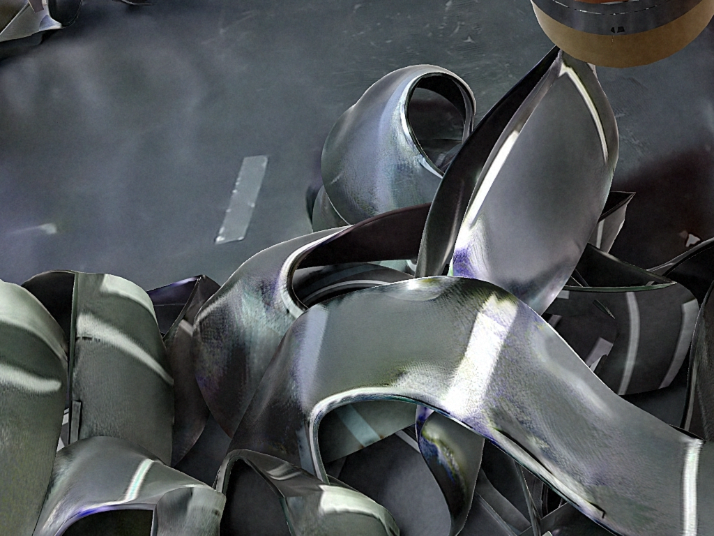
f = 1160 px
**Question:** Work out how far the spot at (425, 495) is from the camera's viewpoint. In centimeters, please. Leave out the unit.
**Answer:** 56.0

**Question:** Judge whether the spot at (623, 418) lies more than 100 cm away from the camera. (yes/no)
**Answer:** No.

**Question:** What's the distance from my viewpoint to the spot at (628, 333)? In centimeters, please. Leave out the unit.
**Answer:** 58.9

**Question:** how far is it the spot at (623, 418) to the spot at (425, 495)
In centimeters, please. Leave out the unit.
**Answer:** 12.8

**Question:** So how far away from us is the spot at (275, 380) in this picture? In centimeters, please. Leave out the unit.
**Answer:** 57.5

